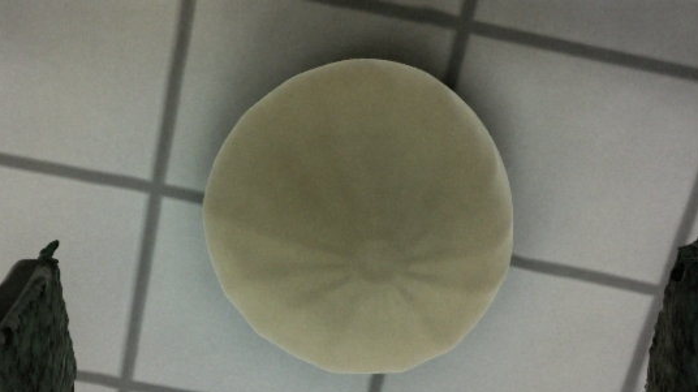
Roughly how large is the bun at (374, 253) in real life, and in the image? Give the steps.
Real span ≈ 4.9 cm
Opposite edges: (293, 77), (425, 361)
Apparent span = sqrt((425 - 293)^2 + (361 - 77)^2) = 313 px
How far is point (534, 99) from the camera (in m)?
0.175
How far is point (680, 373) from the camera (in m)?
0.122
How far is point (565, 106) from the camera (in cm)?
17.5
